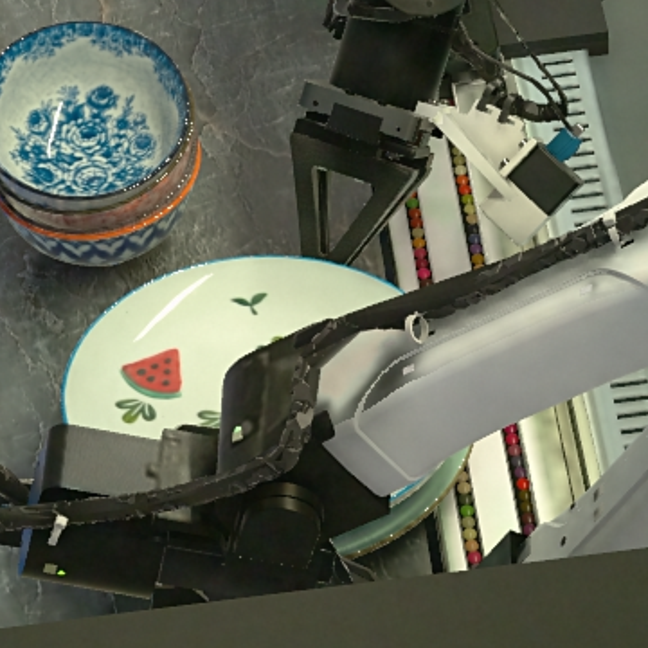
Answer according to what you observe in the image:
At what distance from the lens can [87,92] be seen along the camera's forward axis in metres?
1.977

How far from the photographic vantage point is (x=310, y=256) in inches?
74.73

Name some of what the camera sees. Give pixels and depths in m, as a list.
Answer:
- orange rimmed bowl [62,247]: 1.933 m
- striped bowl [9,206]: 1.938 m
- blue floral bowl [89,148]: 1.970 m

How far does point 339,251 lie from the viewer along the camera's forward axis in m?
1.894

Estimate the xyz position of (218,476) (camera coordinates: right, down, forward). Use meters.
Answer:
(-0.044, 0.063, 1.496)

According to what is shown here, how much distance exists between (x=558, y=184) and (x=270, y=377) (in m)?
0.395

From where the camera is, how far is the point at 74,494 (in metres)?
1.532

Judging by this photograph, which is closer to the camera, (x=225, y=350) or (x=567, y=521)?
(x=567, y=521)

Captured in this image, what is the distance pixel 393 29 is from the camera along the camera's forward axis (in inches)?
73.59

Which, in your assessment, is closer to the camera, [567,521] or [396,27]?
[567,521]

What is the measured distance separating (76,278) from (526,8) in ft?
1.046

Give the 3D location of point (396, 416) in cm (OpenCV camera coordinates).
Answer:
(3.0, 3.8, 147.6)

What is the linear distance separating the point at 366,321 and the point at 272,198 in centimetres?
54.8

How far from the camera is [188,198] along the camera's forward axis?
6.408 ft

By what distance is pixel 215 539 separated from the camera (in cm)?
153.8

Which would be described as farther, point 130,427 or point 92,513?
point 130,427

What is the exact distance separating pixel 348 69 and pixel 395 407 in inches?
17.37

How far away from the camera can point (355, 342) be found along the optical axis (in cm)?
149.7
